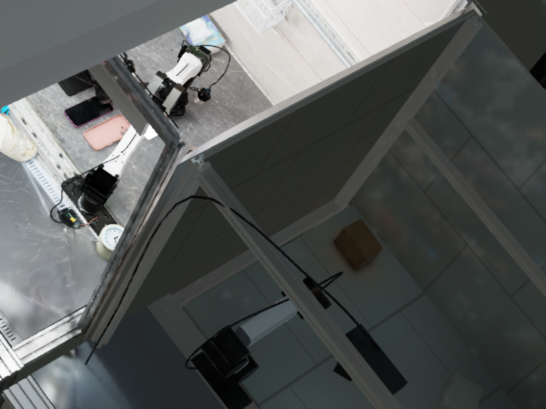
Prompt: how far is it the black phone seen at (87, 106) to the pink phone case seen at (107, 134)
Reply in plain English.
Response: Just about 0.11 meters.

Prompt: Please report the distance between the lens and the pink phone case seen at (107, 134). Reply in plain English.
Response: Maybe 4.55 meters.

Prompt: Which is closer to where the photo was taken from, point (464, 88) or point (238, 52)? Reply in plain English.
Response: Point (464, 88) is the nearer one.

